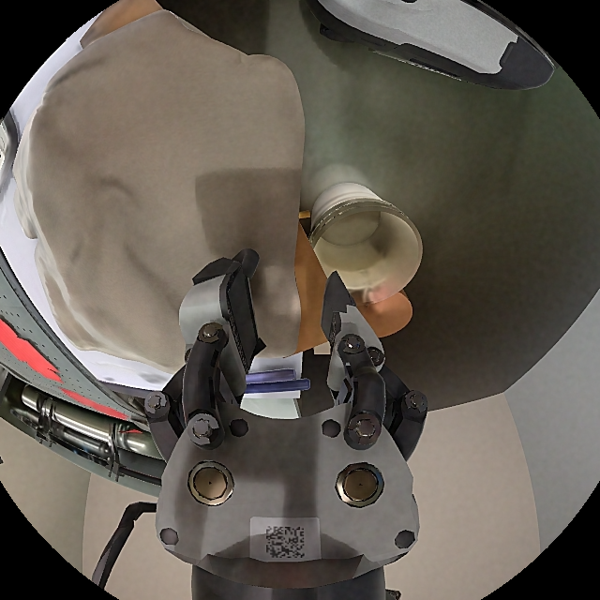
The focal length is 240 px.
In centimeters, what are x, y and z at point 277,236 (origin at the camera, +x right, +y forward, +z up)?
(-1.1, 11.0, 3.0)

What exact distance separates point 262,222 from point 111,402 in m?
0.436

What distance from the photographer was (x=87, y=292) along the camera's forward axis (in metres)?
0.125

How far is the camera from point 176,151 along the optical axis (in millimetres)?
77

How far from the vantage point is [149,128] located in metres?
0.068

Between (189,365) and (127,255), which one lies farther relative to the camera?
(127,255)

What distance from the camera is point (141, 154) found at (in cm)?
7.5

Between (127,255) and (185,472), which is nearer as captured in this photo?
(185,472)

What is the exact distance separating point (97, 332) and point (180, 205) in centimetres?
15.5

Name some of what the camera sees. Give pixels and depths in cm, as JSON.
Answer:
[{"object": "flat red sheet", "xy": [37, 361], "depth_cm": 22.7}, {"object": "purple handled screwdriver", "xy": [292, 375], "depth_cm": 19.3}]

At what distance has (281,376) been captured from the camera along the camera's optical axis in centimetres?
19.3

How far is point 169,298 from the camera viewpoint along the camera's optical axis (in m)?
0.134

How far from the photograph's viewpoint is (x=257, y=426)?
60 mm

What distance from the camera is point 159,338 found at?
16.1 centimetres

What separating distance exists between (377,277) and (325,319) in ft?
2.510

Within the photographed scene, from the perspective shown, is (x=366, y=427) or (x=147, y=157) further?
(x=147, y=157)

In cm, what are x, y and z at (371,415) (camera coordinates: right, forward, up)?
(1.9, 5.8, -3.1)

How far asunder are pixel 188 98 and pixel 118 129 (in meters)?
0.036
